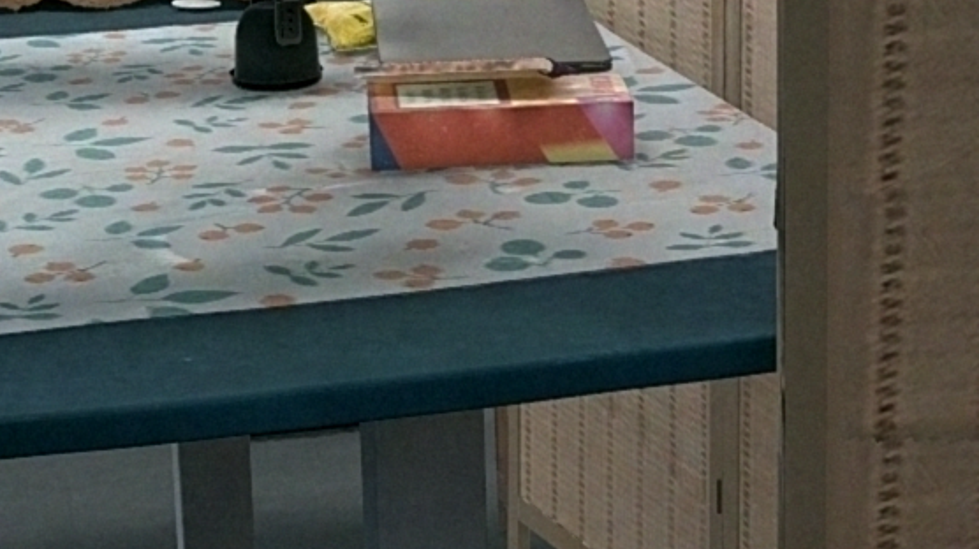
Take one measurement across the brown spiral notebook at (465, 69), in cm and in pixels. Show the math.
Physical size ≈ 18.6 cm
Edge pixels: (354, 73), (572, 67)
Apparent size = √((572 − 354)² + (73 − 67)²) = 218 px
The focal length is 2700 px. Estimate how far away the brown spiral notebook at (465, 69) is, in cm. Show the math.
Distance from the camera = focal length × physical size ÷ apparent size = 2700 × 18.6 ÷ 218 = 230.4 cm
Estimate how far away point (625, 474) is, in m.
2.955
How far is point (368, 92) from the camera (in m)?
2.173
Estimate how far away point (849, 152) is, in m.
1.622
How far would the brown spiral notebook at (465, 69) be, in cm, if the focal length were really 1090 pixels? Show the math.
Distance from the camera = focal length × physical size ÷ apparent size = 1090 × 18.6 ÷ 218 = 93.0 cm
